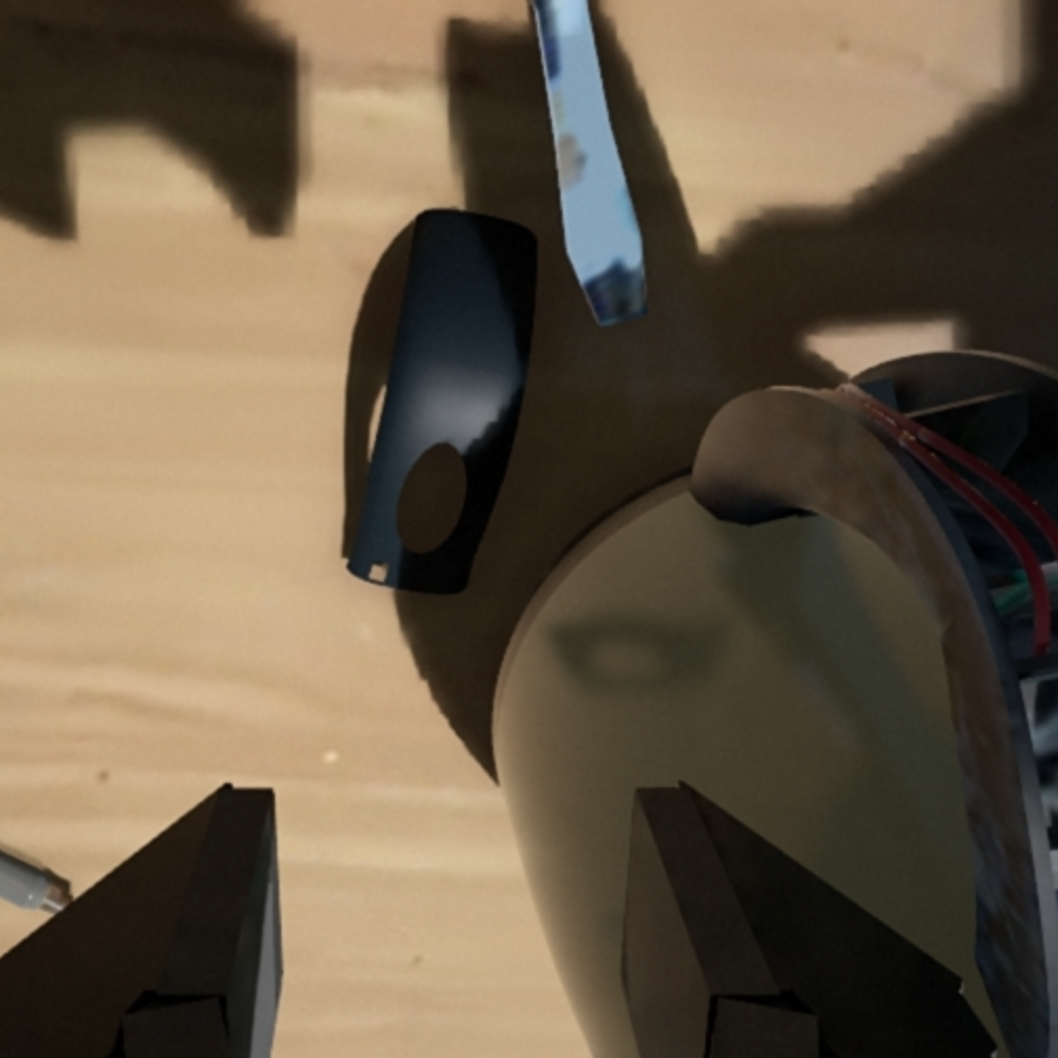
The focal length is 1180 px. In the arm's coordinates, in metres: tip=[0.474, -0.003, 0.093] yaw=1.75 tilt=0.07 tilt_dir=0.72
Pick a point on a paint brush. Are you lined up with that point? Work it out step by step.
Paint brush: pixel (607, 248)
Where the gripper would land: (406, 445)
Error right in the image ≈ 0.049 m
Error up in the image ≈ 0.052 m
Image right, in the arm's axes = (cos(yaw), sin(yaw)) = (cos(1.75), sin(1.75)) = (-0.178, 0.984)
Image up, in the arm's axes = (-sin(yaw), cos(yaw)) = (-0.984, -0.178)
Move = error right × image right + error up × image up = 0.049 × (-0.178, 0.984) + 0.052 × (-0.984, -0.178) = (-0.060, 0.039) m
Goal = tip + move = (0.474, -0.003) + (-0.060, 0.039) = (0.414, 0.036) m
Length of the move = √((-0.060)² + 0.039²) = 0.072 m
Lined up (within 0.02 m)? 0.072 ≥ 0.02, so no
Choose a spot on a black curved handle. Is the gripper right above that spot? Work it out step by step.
Black curved handle: pixel (441, 393)
Where the gripper would land: (406, 445)
Error right in the image ≈ 0.007 m
Error up in the image ≈ 0.022 m
Image right, in the arm's axes = (cos(yaw), sin(yaw)) = (cos(1.75), sin(1.75)) = (-0.178, 0.984)
Image up, in the arm's axes = (-sin(yaw), cos(yaw)) = (-0.984, -0.178)
Move = error right × image right + error up × image up = 0.007 × (-0.178, 0.984) + 0.022 × (-0.984, -0.178) = (-0.023, 0.003) m
Goal = tip + move = (0.474, -0.003) + (-0.023, 0.003) = (0.451, 0.000) m
Length of the move = √((-0.023)² + 0.003²) = 0.023 m
Lined up (within 0.02 m)? 0.023 ≥ 0.02, so no
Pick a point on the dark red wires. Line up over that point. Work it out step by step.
Dark red wires: pixel (1000, 523)
Where the gripper would land: (406, 445)
Error right in the image ≈ 0.066 m
Error up in the image ≈ 0.040 m (measured parallel to the ground, though from here the point appears below the landing spot)
Image right, in the arm's axes = (cos(yaw), sin(yaw)) = (cos(1.75), sin(1.75)) = (-0.178, 0.984)
Image up, in the arm's axes = (-sin(yaw), cos(yaw)) = (-0.984, -0.178)
Move = error right × image right + error up × image up = 0.066 × (-0.178, 0.984) + 0.040 × (-0.984, -0.178) = (-0.051, 0.058) m
Goal = tip + move = (0.474, -0.003) + (-0.051, 0.058) = (0.423, 0.055) m
Length of the move = √((-0.051)² + 0.058²) = 0.077 m
Lined up before the move (within 0.02 m)? 0.077 ≥ 0.02, so no
